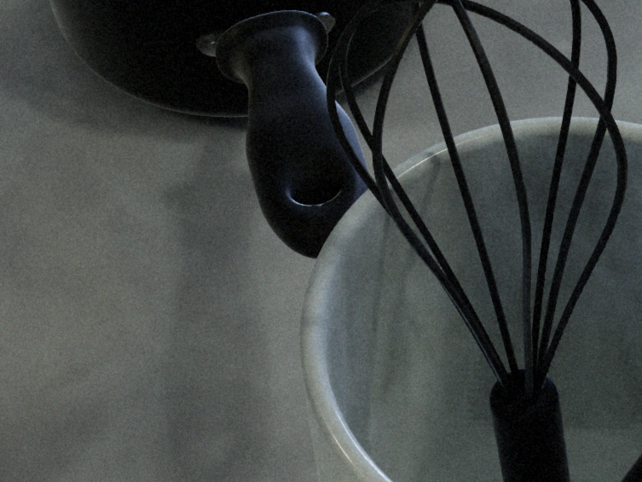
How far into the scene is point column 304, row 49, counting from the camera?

roughly 53.8 cm

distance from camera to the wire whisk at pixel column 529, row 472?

roughly 42.6 cm

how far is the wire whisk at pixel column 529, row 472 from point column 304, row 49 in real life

roughly 17.7 cm

